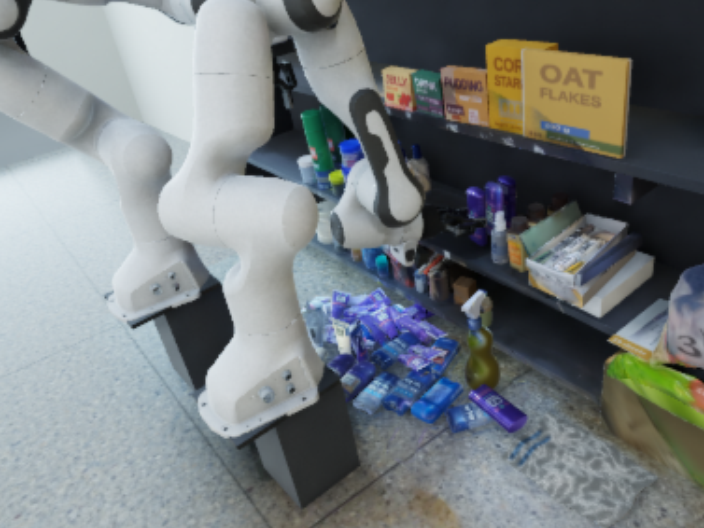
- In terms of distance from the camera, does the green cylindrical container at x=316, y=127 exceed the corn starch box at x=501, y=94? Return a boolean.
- true
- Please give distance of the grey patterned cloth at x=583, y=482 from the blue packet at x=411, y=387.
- 41.2 cm
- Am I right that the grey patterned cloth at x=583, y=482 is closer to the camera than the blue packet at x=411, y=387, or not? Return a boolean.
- true
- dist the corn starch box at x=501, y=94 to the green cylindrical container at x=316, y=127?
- 67.9 cm
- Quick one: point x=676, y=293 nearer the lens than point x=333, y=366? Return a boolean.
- true
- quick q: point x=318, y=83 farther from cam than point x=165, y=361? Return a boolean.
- false
